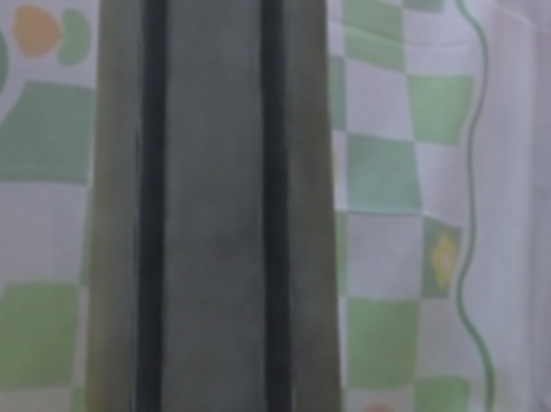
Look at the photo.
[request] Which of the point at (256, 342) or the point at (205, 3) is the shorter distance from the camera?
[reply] the point at (256, 342)
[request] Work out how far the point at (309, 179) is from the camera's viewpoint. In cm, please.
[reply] 11.3 cm
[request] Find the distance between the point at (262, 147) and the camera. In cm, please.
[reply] 12.3 cm
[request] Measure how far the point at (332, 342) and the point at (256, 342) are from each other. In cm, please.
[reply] 1.8 cm
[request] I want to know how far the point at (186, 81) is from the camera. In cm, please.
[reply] 11.6 cm
